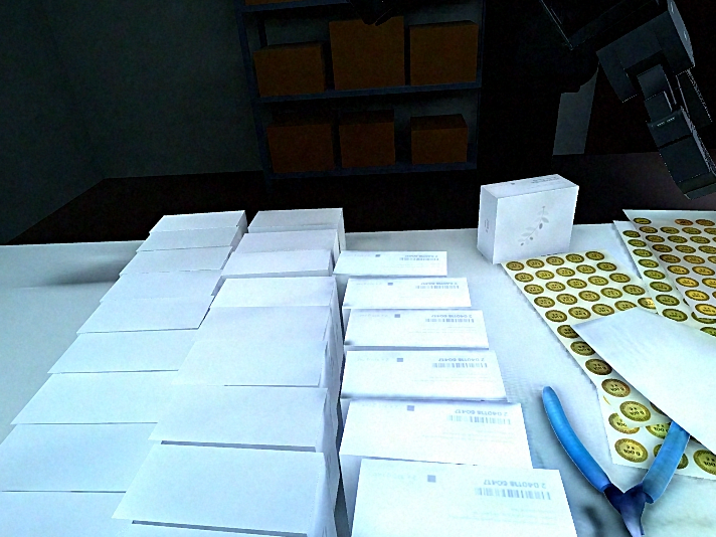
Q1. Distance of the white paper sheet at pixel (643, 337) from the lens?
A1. approx. 45.4 cm

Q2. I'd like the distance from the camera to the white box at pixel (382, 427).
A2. approx. 27.8 cm

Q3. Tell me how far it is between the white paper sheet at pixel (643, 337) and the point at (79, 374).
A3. approx. 48.0 cm

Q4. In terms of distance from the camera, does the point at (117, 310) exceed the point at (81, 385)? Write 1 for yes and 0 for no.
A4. 1

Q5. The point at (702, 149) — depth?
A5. approx. 39.5 cm

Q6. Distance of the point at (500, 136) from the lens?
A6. approx. 112.9 cm

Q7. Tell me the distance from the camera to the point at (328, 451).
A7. approx. 30.9 cm

